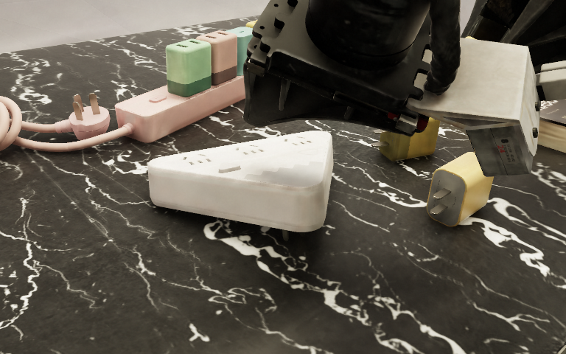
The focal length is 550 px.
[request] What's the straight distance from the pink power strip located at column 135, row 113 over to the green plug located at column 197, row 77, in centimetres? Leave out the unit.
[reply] 7.1
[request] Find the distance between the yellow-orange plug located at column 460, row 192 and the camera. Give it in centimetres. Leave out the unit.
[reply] 38.6
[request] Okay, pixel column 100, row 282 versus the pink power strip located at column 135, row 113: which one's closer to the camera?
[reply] pixel column 100, row 282
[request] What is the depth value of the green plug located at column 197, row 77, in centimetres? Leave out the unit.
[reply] 52.5
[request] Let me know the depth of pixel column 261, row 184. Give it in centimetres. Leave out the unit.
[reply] 35.1
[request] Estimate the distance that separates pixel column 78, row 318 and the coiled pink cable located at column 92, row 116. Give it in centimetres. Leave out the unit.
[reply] 23.9
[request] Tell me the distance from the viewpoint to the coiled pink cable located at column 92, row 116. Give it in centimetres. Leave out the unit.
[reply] 49.5
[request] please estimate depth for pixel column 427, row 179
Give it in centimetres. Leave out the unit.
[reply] 46.4
